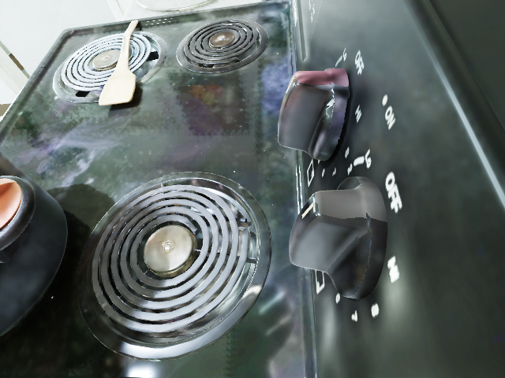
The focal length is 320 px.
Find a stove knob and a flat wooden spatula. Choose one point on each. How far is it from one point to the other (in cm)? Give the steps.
Stove knob: at (349, 224), depth ≈ 11.0 cm
Flat wooden spatula: at (125, 92), depth ≈ 57.1 cm
Gap in the image plane ≈ 32.0 cm
Depth gap = 57.1 - 11.0 = 46.1 cm
Distance = sqrt(gap in the image plane^2 + depth gap^2) = sqrt(32.0^2 + 46.1^2) = 56.1 cm
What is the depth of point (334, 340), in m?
0.147
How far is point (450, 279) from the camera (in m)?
0.077
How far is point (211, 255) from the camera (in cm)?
37.1
